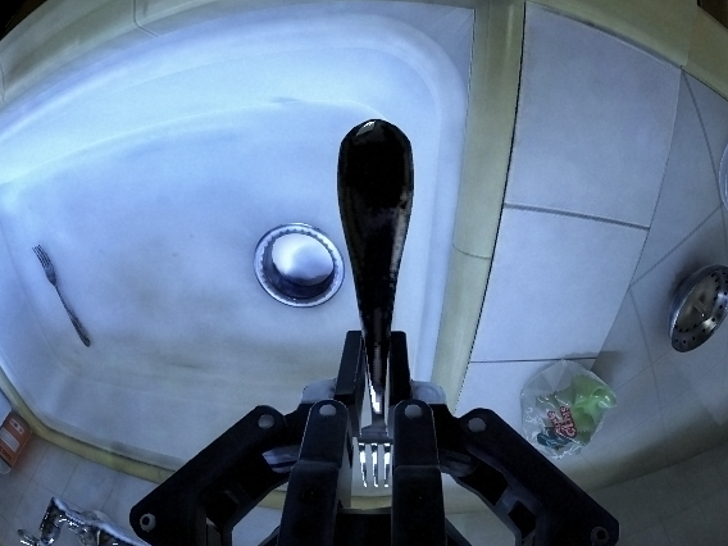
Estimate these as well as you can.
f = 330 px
**Question:** How far do I need to slide sideways to line up with the sink strainer?
**Answer:** 0.241 m to the right

**Question:** How far does the hand have to reach forward to get level with the snack wrapper?
**Answer:** 0.032 m

**Question:** After going 0.08 m forward, am I still short of the sink strainer? True or false?
**Answer:** False

**Question:** How far does the snack wrapper sit to either side of the jaws?
**Answer:** 0.145 m to the right

